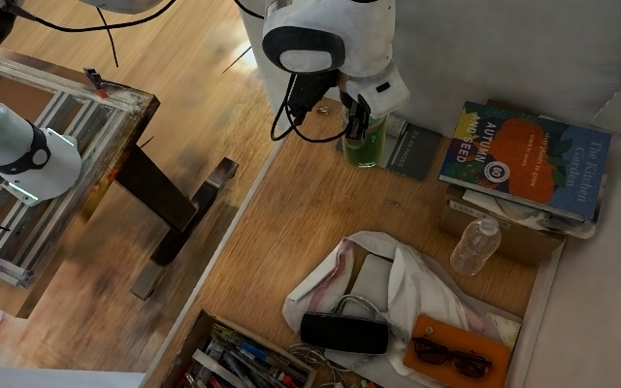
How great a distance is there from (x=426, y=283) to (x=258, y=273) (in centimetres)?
34.0

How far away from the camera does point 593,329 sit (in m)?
0.568

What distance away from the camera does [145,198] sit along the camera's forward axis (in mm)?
1348

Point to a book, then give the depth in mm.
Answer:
[538, 173], 696 mm

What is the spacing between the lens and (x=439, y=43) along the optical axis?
753 mm

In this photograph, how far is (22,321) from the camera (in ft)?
5.488

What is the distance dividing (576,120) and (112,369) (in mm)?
1634

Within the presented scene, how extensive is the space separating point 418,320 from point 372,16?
0.552 meters

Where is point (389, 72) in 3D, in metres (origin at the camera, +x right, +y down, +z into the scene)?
(0.116, -0.178, 0.629)

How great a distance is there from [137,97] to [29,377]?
717mm

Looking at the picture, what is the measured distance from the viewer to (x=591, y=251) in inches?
26.54

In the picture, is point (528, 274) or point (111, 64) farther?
point (111, 64)

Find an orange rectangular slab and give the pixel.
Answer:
(492,350)

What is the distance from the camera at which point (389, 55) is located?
24.06 inches

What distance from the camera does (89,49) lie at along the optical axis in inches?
87.17

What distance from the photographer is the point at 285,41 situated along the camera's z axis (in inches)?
21.58

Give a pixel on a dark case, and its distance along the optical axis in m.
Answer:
(347,333), 0.793 m

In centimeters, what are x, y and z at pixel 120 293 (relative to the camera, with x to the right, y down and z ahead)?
(-74.0, 38.8, 167.9)

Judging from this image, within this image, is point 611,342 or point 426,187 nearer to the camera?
point 611,342

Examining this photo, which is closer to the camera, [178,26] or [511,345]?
[511,345]
